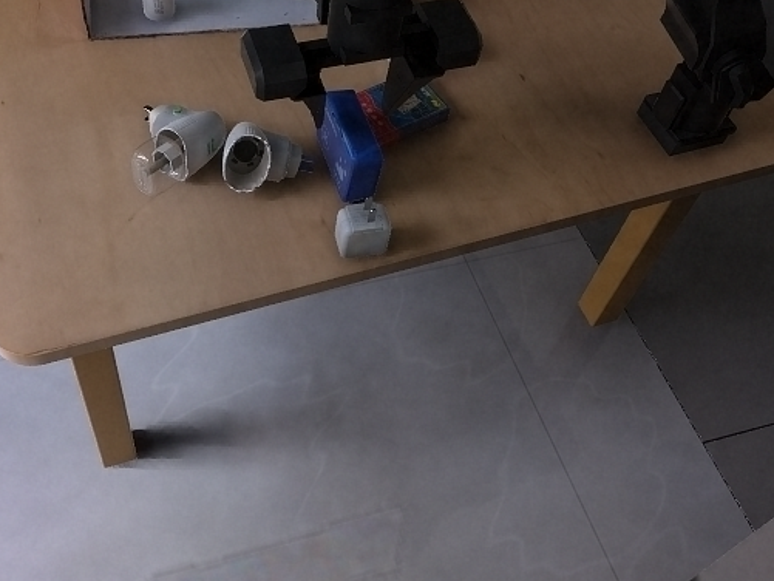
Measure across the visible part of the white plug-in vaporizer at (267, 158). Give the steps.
True span ≈ 5.2 cm
Edge pixels: (256, 188), (278, 134)
Span in the image = √((278 − 256)² + (188 − 134)²) = 58 px
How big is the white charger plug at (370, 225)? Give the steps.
True span ≈ 4.8 cm
Edge pixels: (335, 231), (390, 223)
Span in the image = √((390 − 335)² + (231 − 223)²) = 56 px
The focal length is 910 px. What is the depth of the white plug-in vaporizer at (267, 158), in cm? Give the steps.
Depth = focal length × true span / span in the image = 910 × 5.2 / 58 = 81.6 cm
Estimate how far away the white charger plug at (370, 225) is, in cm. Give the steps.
Depth = focal length × true span / span in the image = 910 × 4.8 / 56 = 78.0 cm
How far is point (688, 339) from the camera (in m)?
1.197
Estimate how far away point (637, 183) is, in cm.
84.5
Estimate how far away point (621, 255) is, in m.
1.096
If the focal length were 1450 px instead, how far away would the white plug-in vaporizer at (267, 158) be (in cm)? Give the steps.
Depth = focal length × true span / span in the image = 1450 × 5.2 / 58 = 130.0 cm
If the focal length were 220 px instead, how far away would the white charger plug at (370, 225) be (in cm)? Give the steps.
Depth = focal length × true span / span in the image = 220 × 4.8 / 56 = 18.9 cm
